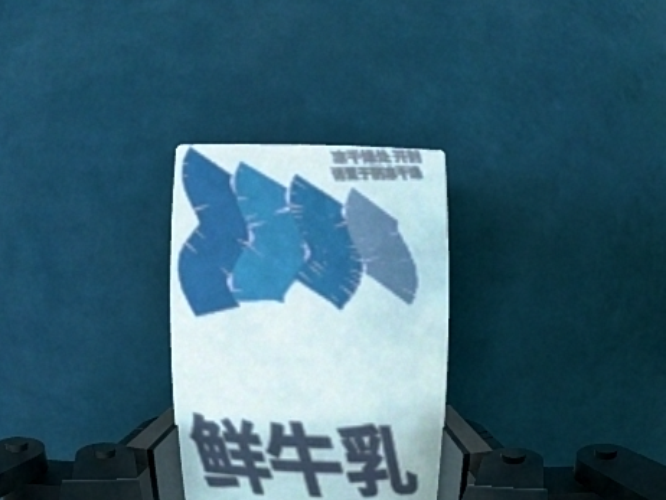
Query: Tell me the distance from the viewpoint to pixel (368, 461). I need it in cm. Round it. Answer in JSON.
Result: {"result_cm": 9}
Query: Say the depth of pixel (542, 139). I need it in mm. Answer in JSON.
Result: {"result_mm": 141}
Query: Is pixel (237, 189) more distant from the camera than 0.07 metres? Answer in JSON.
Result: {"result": true}
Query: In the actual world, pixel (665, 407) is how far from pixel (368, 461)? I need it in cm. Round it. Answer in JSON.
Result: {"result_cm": 14}
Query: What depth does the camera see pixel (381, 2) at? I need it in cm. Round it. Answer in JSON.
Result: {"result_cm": 14}
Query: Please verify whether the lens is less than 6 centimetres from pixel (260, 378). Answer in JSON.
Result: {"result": false}
